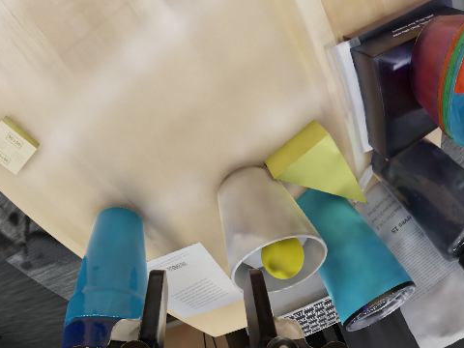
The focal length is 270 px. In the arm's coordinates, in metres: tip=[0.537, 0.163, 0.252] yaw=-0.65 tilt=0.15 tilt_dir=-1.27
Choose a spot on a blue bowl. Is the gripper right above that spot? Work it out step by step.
Blue bowl: at (463, 123)
Going straight down, the gripper lands at: (180, 121)
Gap right in the picture ≈ 0.283 m
Gap up in the picture ≈ 0.046 m
Picture right, in the arm's axes = (cos(yaw), sin(yaw)) = (cos(-0.65), sin(-0.65)) = (0.796, -0.605)
Picture up, in the arm's axes = (-sin(yaw), cos(yaw)) = (0.605, 0.796)
Move = gap right · picture right + gap up · picture up = 0.283 · (0.796, -0.605) + 0.046 · (0.605, 0.796) = (0.253, -0.135) m
Target = tip + move = (0.537, 0.163) + (0.253, -0.135) = (0.790, 0.028) m
Length of the move = √(0.253² + (-0.135)²) = 0.287 m
Lined up (within 0.02 m)? 0.287 ≥ 0.02, so no
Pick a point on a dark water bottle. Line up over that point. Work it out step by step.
Dark water bottle: at (441, 205)
Going straight down, the gripper lands at: (180, 121)
Gap right in the picture ≈ 0.259 m
Gap up in the picture ≈ -0.035 m
Picture right, in the arm's axes = (cos(yaw), sin(yaw)) = (cos(-0.65), sin(-0.65)) = (0.796, -0.605)
Picture up, in the arm's axes = (-sin(yaw), cos(yaw)) = (0.605, 0.796)
Move = gap right · picture right + gap up · picture up = 0.259 · (0.796, -0.605) + (-0.035) · (0.605, 0.796) = (0.185, -0.185) m
Target = tip + move = (0.537, 0.163) + (0.185, -0.185) = (0.722, -0.022) m
Length of the move = √(0.185² + (-0.185)²) = 0.262 m
Lined up to begin with (within 0.02 m)? 0.262 ≥ 0.02, so no
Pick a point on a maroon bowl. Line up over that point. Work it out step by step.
Maroon bowl: at (426, 53)
Going straight down, the gripper lands at: (180, 121)
Gap right in the picture ≈ 0.202 m
Gap up in the picture ≈ 0.102 m
Picture right, in the arm's axes = (cos(yaw), sin(yaw)) = (cos(-0.65), sin(-0.65)) = (0.796, -0.605)
Picture up, in the arm's axes = (-sin(yaw), cos(yaw)) = (0.605, 0.796)
Move = gap right · picture right + gap up · picture up = 0.202 · (0.796, -0.605) + 0.102 · (0.605, 0.796) = (0.223, -0.041) m
Target = tip + move = (0.537, 0.163) + (0.223, -0.041) = (0.760, 0.122) m
Length of the move = √(0.223² + (-0.041)²) = 0.227 m
Lined up to begin with (within 0.02 m)? 0.227 ≥ 0.02, so no
